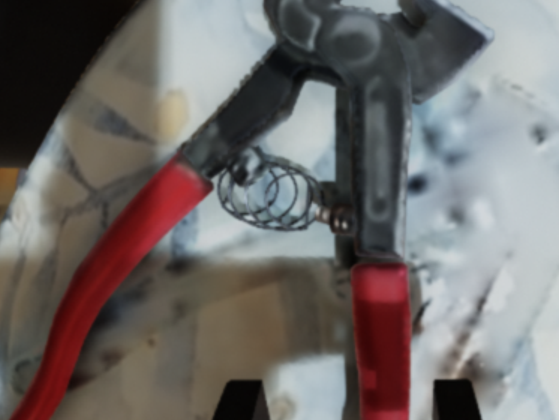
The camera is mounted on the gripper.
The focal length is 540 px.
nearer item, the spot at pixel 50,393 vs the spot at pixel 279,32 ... The spot at pixel 279,32.
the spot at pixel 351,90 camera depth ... 13.1 centimetres.
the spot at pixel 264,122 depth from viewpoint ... 13.7 centimetres.
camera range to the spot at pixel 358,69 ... 12.8 centimetres.
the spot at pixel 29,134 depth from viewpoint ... 22.6 centimetres.
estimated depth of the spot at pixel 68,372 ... 16.2 centimetres.
